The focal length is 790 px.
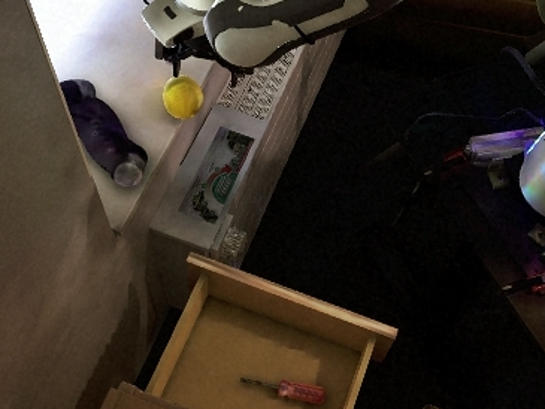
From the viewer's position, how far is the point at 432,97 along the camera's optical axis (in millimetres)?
1493

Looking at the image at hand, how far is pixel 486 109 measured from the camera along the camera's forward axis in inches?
58.53

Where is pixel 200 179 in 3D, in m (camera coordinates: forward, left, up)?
(1.538, 0.137, 0.048)

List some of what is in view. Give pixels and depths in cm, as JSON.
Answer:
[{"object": "yellow lemon", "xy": [182, 97], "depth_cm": 134.8}, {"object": "red screwdriver", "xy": [287, 390], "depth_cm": 140.6}]

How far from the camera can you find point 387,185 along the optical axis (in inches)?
88.36

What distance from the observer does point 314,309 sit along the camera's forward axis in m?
1.37

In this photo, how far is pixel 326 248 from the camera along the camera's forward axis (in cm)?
215.0

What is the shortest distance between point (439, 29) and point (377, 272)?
698mm

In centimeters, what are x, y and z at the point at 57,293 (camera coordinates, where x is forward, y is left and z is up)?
(117.9, 30.7, -12.6)

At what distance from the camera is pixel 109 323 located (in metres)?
1.49

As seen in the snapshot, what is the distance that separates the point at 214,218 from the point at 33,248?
1.651ft

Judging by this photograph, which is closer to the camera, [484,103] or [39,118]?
[39,118]

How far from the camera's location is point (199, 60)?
145.2 centimetres

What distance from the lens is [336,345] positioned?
147.2cm

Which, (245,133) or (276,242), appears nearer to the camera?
(245,133)

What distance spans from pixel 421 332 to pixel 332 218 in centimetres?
40.9

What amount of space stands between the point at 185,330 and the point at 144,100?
0.41 metres

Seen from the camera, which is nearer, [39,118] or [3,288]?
[39,118]
